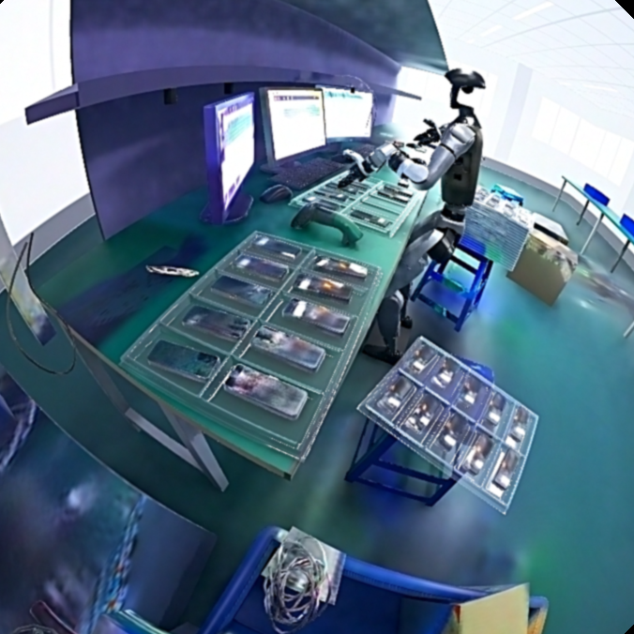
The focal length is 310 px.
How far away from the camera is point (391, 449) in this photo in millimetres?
1121

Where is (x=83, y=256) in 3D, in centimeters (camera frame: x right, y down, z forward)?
(-60.5, -16.1, 62.4)

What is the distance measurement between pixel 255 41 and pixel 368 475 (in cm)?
169.9

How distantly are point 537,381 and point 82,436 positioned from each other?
2.341m

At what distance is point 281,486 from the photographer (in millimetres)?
976

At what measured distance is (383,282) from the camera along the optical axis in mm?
651

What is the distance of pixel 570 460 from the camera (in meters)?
1.070

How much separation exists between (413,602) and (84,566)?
89.5 centimetres

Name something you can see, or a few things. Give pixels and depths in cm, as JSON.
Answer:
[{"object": "clear plastic tray", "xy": [382, 209], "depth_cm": 94.4}, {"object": "blue stool", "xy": [383, 443], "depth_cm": 80.7}, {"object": "monitor", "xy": [306, 124], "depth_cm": 104.6}]

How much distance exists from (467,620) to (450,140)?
4.051 feet

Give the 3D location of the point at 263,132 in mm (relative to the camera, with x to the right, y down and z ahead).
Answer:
(-228, -798, 1144)

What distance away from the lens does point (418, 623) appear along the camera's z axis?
524mm

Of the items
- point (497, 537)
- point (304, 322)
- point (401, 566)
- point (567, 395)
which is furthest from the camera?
point (567, 395)

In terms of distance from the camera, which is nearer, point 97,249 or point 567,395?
point 97,249

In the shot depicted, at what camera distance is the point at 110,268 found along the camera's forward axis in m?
0.596

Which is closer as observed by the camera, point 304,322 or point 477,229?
point 304,322

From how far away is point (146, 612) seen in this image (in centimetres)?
36.0

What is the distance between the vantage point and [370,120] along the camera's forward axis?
4.745 feet
